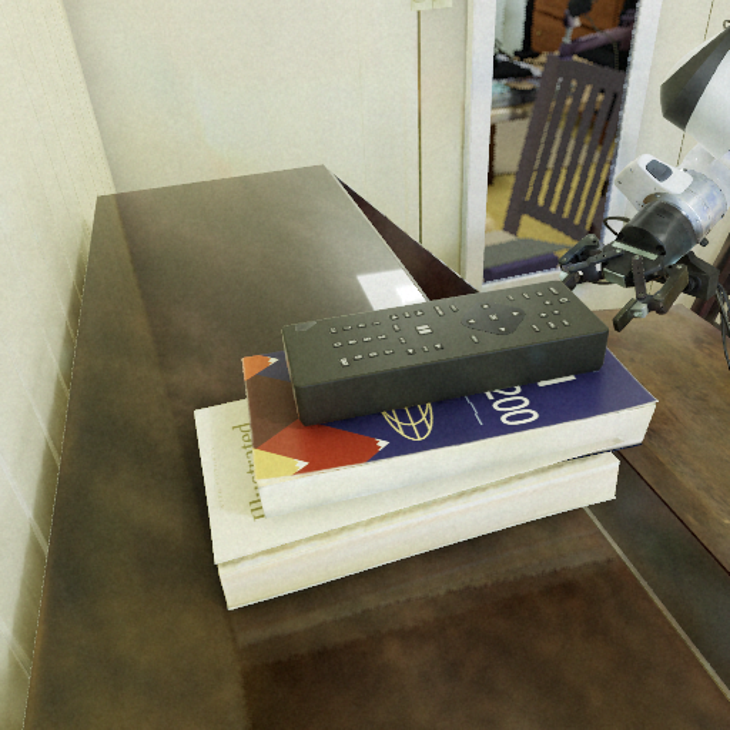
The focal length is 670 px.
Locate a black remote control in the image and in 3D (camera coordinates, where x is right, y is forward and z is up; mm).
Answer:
[394, 338], at (14, 330, 13)

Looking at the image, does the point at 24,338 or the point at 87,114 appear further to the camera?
the point at 87,114

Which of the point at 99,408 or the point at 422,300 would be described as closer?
the point at 99,408

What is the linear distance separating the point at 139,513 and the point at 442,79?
1.089 m

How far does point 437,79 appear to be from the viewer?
1217 mm

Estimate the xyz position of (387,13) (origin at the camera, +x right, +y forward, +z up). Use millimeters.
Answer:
(38, 1135, 599)

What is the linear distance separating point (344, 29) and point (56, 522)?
3.374 feet

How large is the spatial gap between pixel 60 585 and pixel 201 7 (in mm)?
1012

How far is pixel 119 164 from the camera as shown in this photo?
1.158 m

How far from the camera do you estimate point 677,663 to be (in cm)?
26.8

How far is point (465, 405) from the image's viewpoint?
32.6cm

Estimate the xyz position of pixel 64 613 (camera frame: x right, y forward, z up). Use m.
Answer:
(-0.136, 0.302, -0.113)

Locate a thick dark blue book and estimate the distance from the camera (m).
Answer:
[599, 412], 0.313 m

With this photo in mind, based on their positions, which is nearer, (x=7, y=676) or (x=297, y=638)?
(x=297, y=638)

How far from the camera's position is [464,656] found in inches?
10.84

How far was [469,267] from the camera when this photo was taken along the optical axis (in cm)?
142.8

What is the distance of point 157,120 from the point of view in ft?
3.725

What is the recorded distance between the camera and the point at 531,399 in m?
0.325

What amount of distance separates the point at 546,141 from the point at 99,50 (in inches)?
32.68
